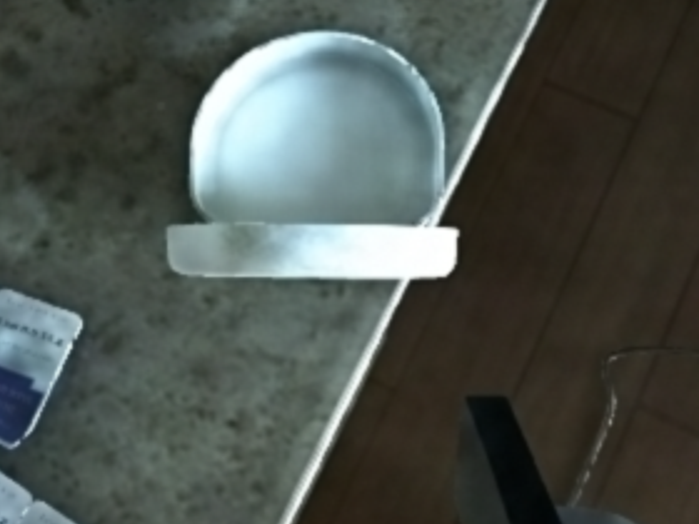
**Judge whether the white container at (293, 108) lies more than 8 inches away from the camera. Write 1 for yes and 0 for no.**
1

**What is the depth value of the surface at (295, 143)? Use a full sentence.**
From where the picture was taken, the surface at (295, 143) is about 12.9 inches away.

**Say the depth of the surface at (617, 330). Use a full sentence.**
Measured from the camera, the surface at (617, 330) is 48.0 inches away.

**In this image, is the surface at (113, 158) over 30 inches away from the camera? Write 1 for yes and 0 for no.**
0

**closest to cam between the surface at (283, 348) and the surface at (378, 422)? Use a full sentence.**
Between the surface at (283, 348) and the surface at (378, 422), the one more in the foreground is the surface at (283, 348).

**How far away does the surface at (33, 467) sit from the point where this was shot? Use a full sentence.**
Looking through the camera, the surface at (33, 467) is about 12.0 inches away.

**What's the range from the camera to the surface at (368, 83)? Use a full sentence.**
The surface at (368, 83) sits 13.1 inches from the camera.

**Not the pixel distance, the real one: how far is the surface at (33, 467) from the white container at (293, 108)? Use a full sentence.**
The real-world distance between the surface at (33, 467) and the white container at (293, 108) is approximately 5.6 inches.

